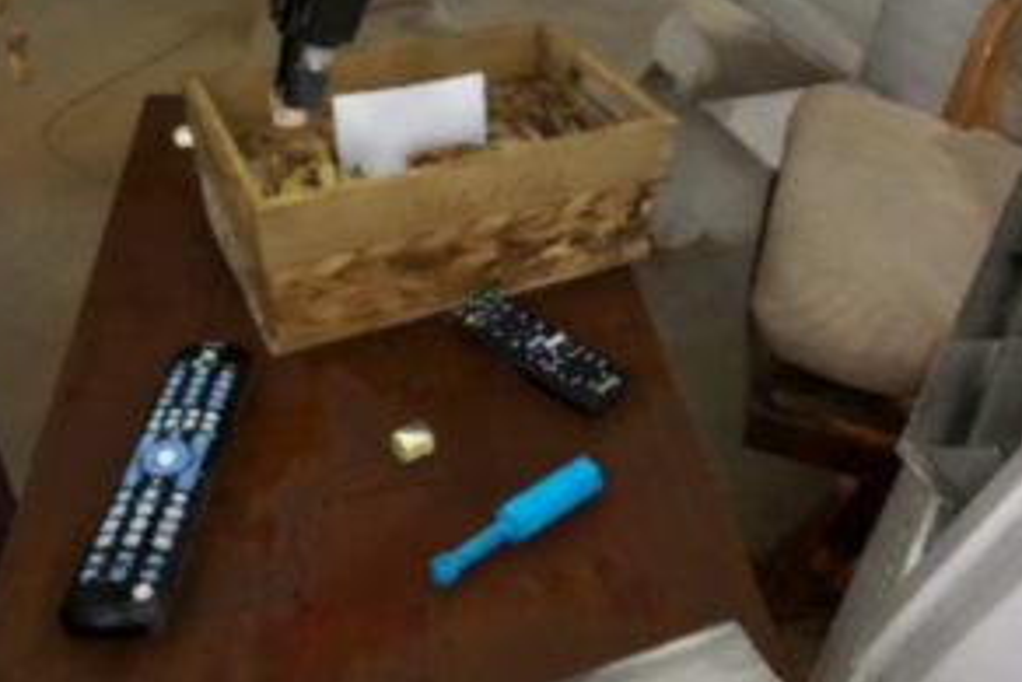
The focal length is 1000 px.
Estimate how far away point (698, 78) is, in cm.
155.2
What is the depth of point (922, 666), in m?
0.395
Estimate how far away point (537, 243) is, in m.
0.706
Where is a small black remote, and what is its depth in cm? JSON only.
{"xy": [498, 320], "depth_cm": 67.4}
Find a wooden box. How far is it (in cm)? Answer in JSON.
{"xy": [320, 243], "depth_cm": 61.6}
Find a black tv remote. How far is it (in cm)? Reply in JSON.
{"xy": [190, 400], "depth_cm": 57.8}
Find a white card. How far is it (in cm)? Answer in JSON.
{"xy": [432, 124], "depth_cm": 81.9}
